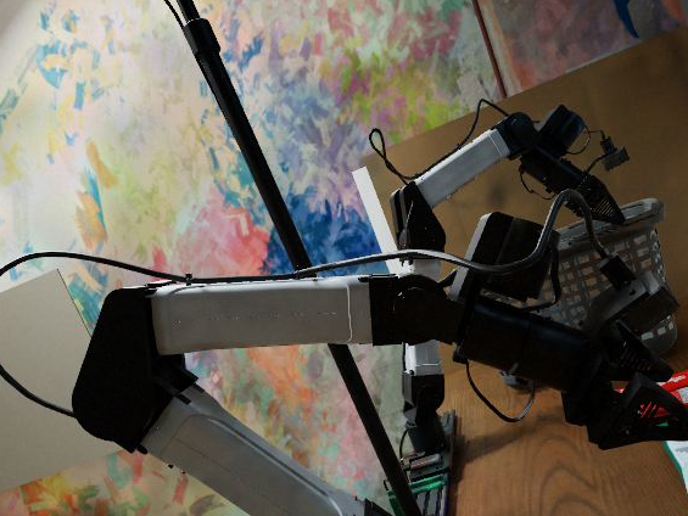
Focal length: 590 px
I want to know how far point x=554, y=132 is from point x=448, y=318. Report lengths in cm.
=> About 69.9 centimeters
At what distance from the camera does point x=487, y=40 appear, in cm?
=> About 148.9 centimeters
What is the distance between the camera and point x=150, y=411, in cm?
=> About 47.3 centimeters
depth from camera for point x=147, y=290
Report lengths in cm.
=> About 48.5 centimeters
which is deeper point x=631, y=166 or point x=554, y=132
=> Point x=631, y=166
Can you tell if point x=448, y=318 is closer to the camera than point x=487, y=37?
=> Yes
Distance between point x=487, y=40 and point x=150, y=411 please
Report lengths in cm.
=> About 130.9 centimeters
